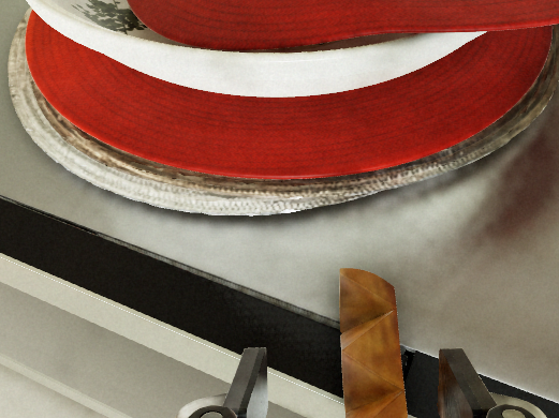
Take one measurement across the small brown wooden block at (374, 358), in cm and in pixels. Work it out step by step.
Physical size ≈ 2.4 cm
Opposite edges: (341, 360), (401, 357)
Size in the image = √((401 − 341)² + (360 − 357)²) = 60 px
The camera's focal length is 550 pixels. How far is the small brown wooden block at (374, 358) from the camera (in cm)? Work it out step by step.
Depth = focal length × physical size / size in the image = 550 × 2.4 / 60 = 22.0 cm
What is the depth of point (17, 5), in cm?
43.6
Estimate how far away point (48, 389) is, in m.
0.547
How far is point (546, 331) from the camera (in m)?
0.247
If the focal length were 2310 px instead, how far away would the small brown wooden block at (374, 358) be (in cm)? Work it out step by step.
Depth = focal length × physical size / size in the image = 2310 × 2.4 / 60 = 92.4 cm
